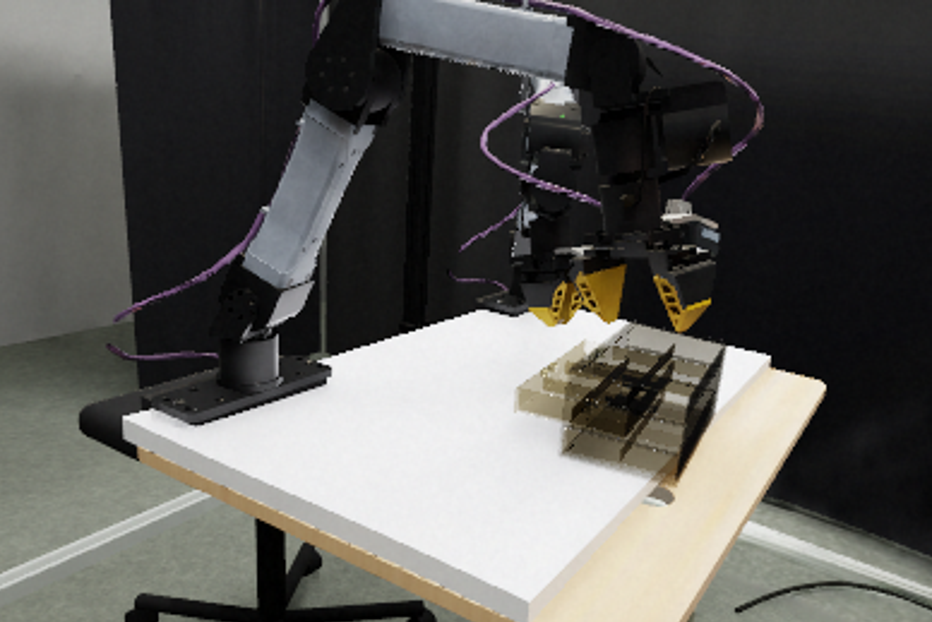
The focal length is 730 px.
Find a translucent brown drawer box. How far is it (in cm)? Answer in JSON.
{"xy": [642, 409], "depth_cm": 74.3}
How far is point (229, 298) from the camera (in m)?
0.769
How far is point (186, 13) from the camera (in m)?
2.224
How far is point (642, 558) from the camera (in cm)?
66.0
